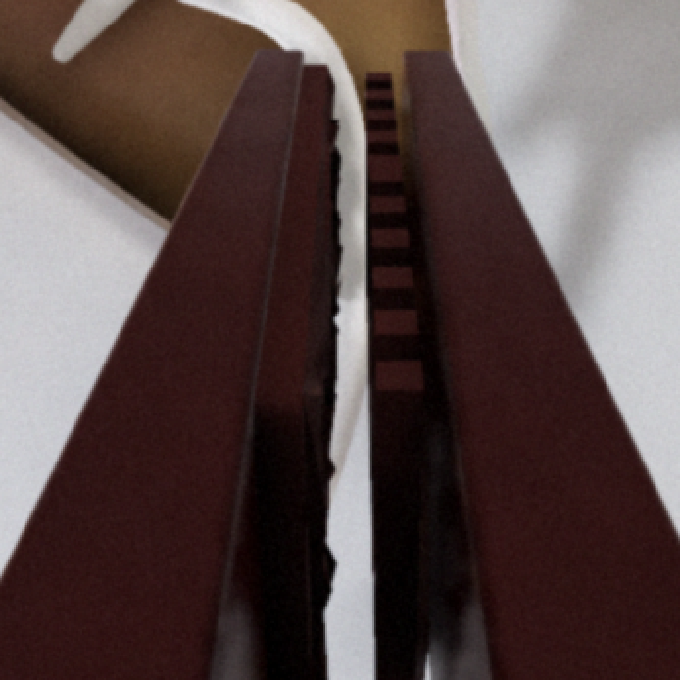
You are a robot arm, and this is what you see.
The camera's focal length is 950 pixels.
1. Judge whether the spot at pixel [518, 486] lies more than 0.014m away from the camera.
yep
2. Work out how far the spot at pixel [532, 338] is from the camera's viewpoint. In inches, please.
1.6
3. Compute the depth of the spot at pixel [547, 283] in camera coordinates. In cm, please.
4.5
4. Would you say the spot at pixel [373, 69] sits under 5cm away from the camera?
nope
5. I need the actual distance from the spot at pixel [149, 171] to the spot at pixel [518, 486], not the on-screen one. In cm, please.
8.9
